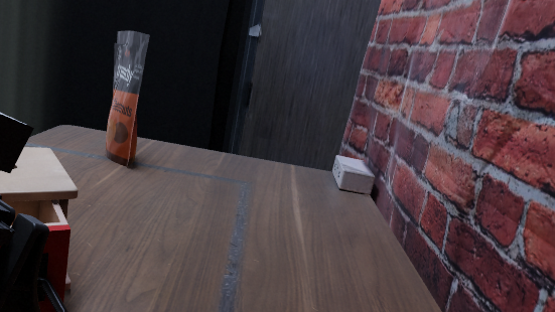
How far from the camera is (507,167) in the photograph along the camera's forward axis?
0.508 meters

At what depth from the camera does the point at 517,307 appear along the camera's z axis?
45.7 cm

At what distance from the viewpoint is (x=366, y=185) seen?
1.022 meters

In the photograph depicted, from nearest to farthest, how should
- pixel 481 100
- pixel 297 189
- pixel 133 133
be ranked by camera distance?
pixel 481 100 < pixel 133 133 < pixel 297 189

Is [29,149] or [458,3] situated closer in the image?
[29,149]

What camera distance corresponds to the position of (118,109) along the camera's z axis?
92.1cm

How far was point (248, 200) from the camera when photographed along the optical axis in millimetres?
857

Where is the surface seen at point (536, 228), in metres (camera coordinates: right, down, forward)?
(0.246, 0.069, 0.446)

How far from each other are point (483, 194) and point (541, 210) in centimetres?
10.6

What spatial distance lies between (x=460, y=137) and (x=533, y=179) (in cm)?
16.6

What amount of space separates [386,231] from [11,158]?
2.273ft

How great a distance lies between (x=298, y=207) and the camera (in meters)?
0.869

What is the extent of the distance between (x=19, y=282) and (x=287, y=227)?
52.2 centimetres

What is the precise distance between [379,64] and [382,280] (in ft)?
2.153

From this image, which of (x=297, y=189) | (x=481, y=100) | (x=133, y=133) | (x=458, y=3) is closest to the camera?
(x=481, y=100)

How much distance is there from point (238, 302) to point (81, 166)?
489 mm

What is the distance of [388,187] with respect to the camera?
0.943 m

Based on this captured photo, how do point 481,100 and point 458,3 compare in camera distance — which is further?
point 458,3

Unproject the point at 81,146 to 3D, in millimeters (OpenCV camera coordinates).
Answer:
(-411, -20, 993)

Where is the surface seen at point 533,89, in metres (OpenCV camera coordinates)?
(0.263, -0.069, 0.484)

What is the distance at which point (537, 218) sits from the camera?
0.446 meters

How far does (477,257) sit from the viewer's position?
54.0cm

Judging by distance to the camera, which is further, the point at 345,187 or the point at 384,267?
the point at 345,187
